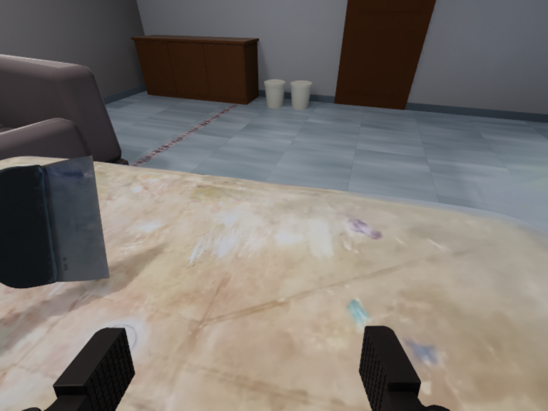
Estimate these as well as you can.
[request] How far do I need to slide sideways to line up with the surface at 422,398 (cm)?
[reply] right 16.1cm
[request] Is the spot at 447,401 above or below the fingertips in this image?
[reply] below
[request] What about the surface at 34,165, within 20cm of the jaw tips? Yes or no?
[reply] no
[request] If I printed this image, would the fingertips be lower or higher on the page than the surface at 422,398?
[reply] higher
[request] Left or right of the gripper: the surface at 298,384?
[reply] right
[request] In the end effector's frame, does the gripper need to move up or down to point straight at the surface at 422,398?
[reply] down
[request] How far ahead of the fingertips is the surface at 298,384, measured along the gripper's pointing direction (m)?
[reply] ~0.149m
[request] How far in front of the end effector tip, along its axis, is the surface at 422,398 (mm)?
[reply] ~137mm
